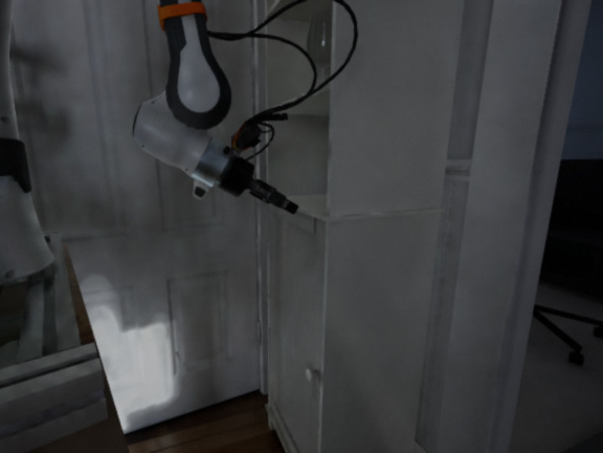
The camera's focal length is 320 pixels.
1. I'm wondering how far the white cabinet door @ (x=287, y=278) is from point (x=129, y=406).
73.4 cm
2. I'd like to know the distance between point (x=497, y=411) and point (x=523, y=199).
45.6 cm
3. How far into the scene is the white cabinet door @ (x=287, y=278), counting from the camera?
89.7 cm
4. Is point (x=292, y=290) less than 180 cm out from the lens?
yes
5. closer one? point (x=497, y=411) / point (x=169, y=203)
point (x=497, y=411)
6. What's the distance to point (x=114, y=43) from the camera position?
82.0 cm
7. Which is closer to where the photo was taken from, point (x=585, y=428) or point (x=523, y=199)?
point (x=523, y=199)
